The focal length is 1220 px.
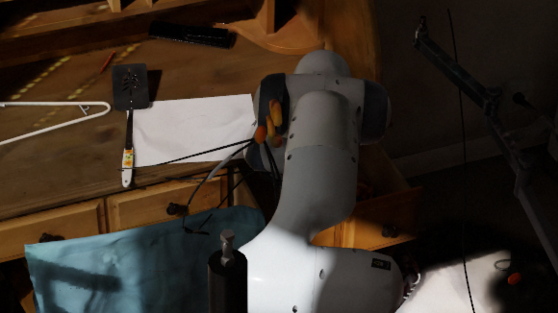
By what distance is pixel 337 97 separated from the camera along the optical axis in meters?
1.821

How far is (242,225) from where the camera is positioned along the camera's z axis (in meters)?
2.388

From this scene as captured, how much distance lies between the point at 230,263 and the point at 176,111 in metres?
1.607

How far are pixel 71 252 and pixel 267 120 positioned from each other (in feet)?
1.914

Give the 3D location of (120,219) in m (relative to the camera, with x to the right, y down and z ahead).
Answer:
(-0.329, 0.131, 2.537)

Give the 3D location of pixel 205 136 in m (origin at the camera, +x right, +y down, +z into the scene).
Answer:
(-0.156, -0.042, 2.582)

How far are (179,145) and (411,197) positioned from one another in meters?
0.497

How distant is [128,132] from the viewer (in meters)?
2.581

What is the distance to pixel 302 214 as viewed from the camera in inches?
68.36

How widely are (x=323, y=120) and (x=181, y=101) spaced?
36.47 inches

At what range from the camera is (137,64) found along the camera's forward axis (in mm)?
2690

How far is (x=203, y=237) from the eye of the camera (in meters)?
2.380

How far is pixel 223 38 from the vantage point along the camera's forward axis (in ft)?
9.236

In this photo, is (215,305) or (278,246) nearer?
(215,305)

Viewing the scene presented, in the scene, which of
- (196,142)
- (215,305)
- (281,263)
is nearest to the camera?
(215,305)

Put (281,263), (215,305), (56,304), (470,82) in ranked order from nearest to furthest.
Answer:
1. (215,305)
2. (281,263)
3. (470,82)
4. (56,304)

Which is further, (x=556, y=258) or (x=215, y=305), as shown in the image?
(x=556, y=258)

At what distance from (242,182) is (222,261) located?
1.495m

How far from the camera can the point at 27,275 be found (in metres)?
2.731

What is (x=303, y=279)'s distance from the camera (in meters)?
1.701

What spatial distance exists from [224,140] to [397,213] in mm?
395

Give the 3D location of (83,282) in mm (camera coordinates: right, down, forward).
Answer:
(-369, 239, 2302)

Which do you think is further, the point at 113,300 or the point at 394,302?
the point at 113,300
